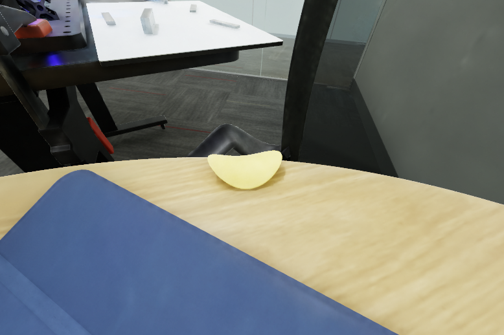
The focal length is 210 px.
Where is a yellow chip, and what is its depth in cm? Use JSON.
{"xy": [251, 170], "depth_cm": 14.8}
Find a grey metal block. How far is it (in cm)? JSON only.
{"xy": [148, 25], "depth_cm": 24.5}
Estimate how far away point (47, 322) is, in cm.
8.6
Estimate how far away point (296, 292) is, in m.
0.082
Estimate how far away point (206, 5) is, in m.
0.402
